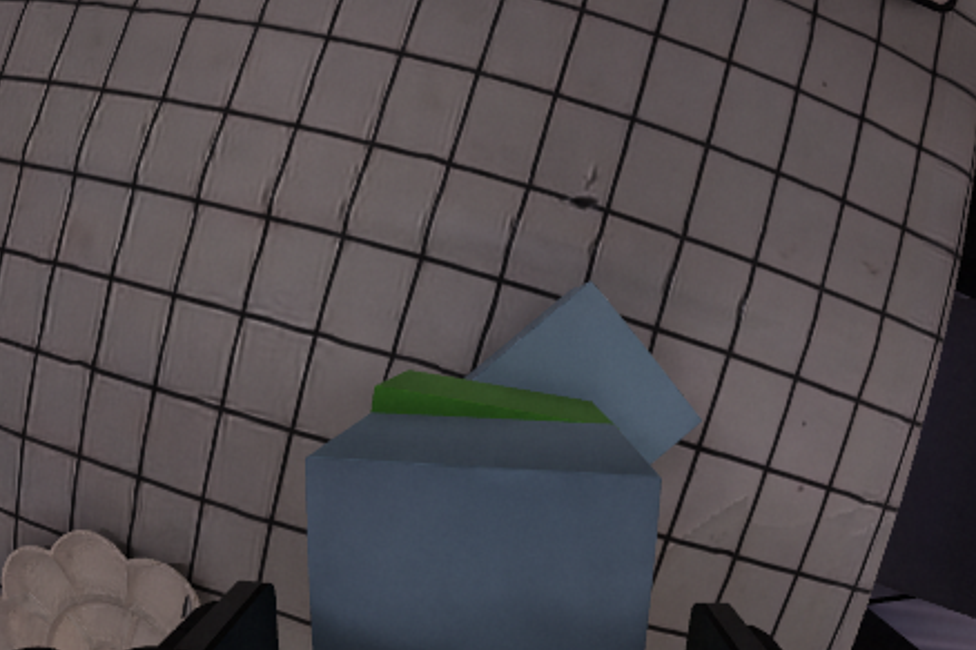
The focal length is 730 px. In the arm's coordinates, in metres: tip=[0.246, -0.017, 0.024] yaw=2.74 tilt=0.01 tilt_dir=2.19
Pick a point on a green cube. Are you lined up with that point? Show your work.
Green cube: at (388, 395)
Going straight down, the gripper lands at: (484, 541)
Gap right in the picture ≈ -0.030 m
Gap up in the picture ≈ 0.042 m
Picture right, in the arm's axes = (cos(yaw), sin(yaw)) = (cos(2.74), sin(2.74)) = (-0.920, 0.391)
Picture up, in the arm's axes = (-sin(yaw), cos(yaw)) = (-0.391, -0.920)
Move = gap right × picture right + gap up × picture up = -0.030 × (-0.920, 0.391) + 0.042 × (-0.391, -0.920) = (0.011, -0.050) m
Goal = tip + move = (0.246, -0.017) + (0.011, -0.050) = (0.257, -0.067) m
Distance to move = √(0.011² + (-0.050)²) = 0.051 m
Lined up (within 0.02 m)? 0.051 ≥ 0.02, so no
